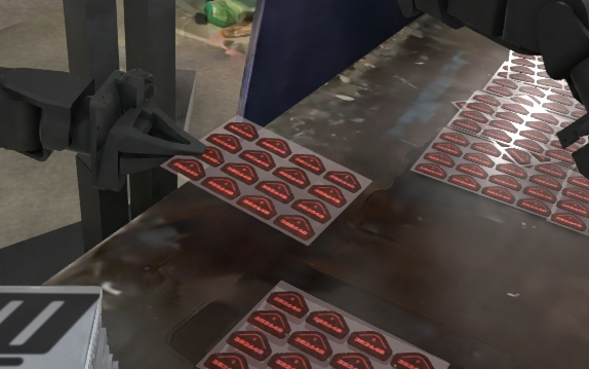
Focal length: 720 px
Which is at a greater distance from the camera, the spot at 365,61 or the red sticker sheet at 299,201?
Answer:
The spot at 365,61.
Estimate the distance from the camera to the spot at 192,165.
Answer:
67 centimetres.
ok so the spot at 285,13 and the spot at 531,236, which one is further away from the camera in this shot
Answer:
The spot at 285,13.
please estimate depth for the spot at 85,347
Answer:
43 centimetres.
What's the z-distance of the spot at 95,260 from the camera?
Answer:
65 centimetres.
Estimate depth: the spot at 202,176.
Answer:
66 centimetres.
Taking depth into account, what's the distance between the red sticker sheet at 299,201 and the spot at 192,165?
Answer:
11 centimetres.
